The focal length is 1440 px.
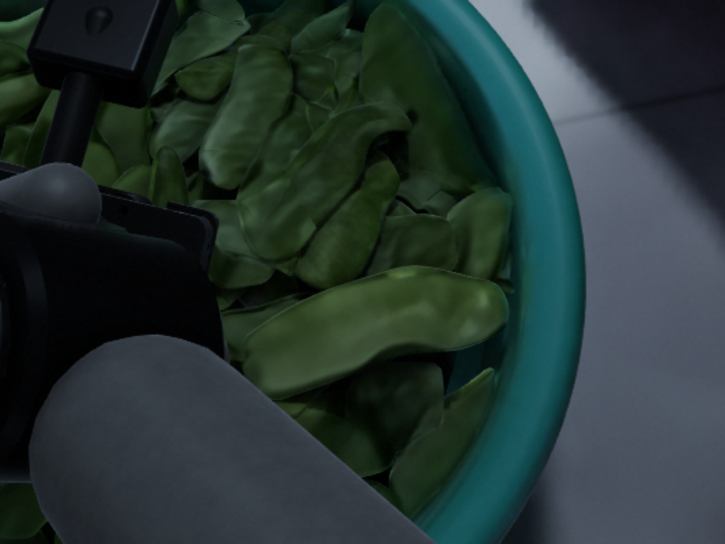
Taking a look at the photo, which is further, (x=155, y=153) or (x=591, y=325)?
(x=591, y=325)

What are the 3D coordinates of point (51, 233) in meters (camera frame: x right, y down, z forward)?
(-0.072, -0.009, 0.335)

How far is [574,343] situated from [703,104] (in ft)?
0.881

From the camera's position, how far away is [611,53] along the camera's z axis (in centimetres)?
84.9

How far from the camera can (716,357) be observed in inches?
31.30

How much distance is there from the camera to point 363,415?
24.89 inches

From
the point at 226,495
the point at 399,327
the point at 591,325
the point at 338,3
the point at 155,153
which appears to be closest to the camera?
the point at 226,495

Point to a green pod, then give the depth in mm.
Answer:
[386,314], 618 mm

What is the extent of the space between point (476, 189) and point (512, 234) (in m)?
0.028

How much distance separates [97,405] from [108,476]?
1.8cm

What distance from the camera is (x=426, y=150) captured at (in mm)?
680

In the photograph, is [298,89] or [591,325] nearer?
[298,89]

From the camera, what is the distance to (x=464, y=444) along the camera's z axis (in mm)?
652

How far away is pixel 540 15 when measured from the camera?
0.857 metres

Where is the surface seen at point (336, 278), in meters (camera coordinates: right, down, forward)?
(-0.011, 0.003, 0.634)

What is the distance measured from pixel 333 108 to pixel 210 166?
86 millimetres

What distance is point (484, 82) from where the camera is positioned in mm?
665

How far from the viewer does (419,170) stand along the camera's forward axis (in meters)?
0.683
